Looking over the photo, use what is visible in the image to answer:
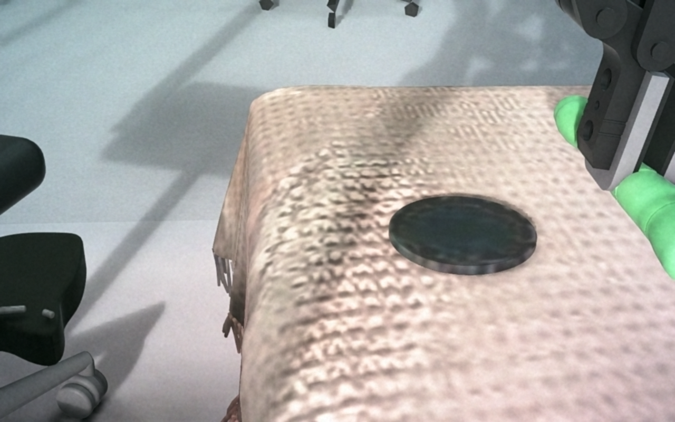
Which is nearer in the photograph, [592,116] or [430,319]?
[592,116]

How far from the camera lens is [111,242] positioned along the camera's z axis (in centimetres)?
185.1

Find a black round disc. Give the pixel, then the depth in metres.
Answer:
(452, 241), 0.338 metres

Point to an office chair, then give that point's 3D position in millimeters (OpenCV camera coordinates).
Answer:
[29,305], at (-182, 56, 515)

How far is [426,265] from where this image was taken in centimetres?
32.6

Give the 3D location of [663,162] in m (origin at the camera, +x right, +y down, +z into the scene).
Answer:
(0.093, -0.014, 0.250)

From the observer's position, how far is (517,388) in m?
0.264

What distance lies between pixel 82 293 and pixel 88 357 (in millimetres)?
827

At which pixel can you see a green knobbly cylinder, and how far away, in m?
(643, 200), 0.241 m

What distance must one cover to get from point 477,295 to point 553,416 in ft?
0.219

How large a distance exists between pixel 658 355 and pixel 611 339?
1.5cm

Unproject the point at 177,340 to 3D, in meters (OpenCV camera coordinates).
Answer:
(-0.282, 0.229, 1.545)

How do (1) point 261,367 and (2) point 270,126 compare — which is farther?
(2) point 270,126

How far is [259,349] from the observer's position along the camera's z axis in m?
0.295

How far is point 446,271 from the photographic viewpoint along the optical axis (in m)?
0.324

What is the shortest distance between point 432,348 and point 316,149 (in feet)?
0.540

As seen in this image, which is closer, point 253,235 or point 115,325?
point 253,235

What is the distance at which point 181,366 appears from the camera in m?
1.479

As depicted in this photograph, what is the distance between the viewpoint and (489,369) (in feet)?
0.892

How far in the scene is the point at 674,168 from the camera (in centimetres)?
25.1
